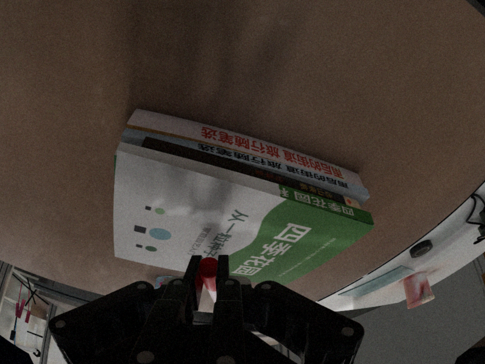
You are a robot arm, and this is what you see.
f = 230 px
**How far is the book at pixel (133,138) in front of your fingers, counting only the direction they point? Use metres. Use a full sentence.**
Measured along the approach axis, the fingertips are short of the book at pixel (133,138) by 0.013 m.

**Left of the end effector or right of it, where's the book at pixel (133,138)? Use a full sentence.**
For alignment with the book at pixel (133,138), the direction of travel is left.

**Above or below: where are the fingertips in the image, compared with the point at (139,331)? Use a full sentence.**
The fingertips appear above the point at (139,331) in the image.

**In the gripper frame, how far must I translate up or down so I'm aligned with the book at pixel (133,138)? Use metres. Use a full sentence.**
In the eye-in-hand camera, the up/down gap between the gripper's aim and the book at pixel (133,138) is 0.093 m up.

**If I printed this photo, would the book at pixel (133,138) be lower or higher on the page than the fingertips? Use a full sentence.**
In the photo, the book at pixel (133,138) appears higher than the fingertips.

